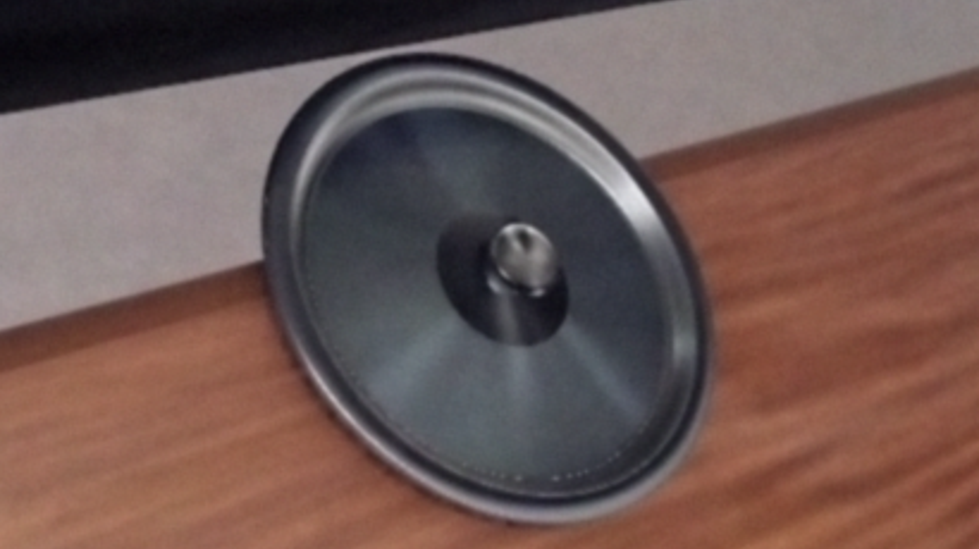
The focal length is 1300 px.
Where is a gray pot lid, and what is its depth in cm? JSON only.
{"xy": [533, 397], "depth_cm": 24.0}
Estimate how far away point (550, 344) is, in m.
0.245
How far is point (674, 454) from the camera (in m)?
0.247
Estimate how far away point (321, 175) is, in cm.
23.9
